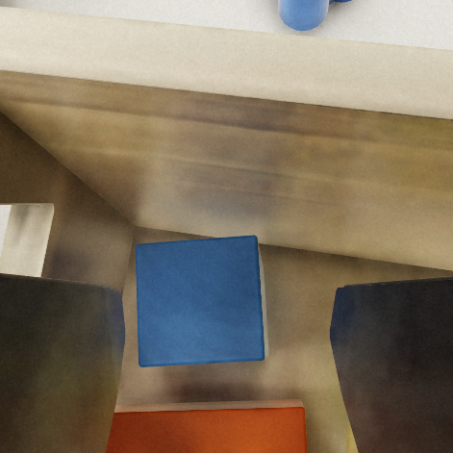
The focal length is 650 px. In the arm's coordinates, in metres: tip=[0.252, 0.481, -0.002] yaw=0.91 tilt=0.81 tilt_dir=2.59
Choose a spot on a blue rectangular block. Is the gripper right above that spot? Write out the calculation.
Blue rectangular block: at (189, 293)
Where the gripper would land: (240, 318)
Gap right in the picture ≈ -0.011 m
Gap up in the picture ≈ 0.005 m
Picture right, in the arm's axes = (cos(yaw), sin(yaw)) = (cos(0.91), sin(0.91)) = (0.614, 0.790)
Picture up, in the arm's axes = (-sin(yaw), cos(yaw)) = (-0.790, 0.614)
Move = gap right * picture right + gap up * picture up = -0.011 * (0.614, 0.790) + 0.005 * (-0.790, 0.614) = (-0.011, -0.006) m
Target = tip + move = (0.252, 0.481) + (-0.011, -0.006) = (0.241, 0.475) m
Distance to move = sqrt((-0.011)^2 + (-0.006)^2) = 0.013 m
Lined up (within 0.02 m)? 0.013 < 0.02, so yes
